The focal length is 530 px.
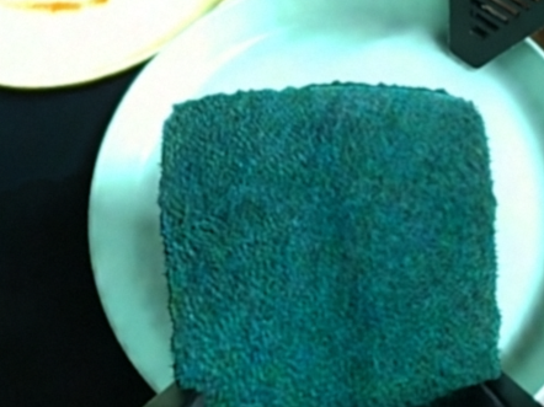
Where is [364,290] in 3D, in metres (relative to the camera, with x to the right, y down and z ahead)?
(0.014, 0.013, 0.077)

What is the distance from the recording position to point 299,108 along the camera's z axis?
0.09 m

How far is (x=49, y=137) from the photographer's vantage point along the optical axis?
0.21 metres

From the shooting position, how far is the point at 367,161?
0.08 m

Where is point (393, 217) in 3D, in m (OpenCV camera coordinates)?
(0.019, 0.002, 0.080)

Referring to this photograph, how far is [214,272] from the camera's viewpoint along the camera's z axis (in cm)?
7.9

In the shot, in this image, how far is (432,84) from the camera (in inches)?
7.79

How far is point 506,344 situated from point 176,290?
0.13 m

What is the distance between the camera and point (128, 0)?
222 mm

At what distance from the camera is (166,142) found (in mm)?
86

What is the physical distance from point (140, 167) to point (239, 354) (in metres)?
0.14

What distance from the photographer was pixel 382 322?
75mm

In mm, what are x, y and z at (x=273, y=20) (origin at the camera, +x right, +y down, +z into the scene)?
(-1, -77, 211)

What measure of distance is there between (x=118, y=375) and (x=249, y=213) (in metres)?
0.13

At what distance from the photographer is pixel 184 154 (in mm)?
86
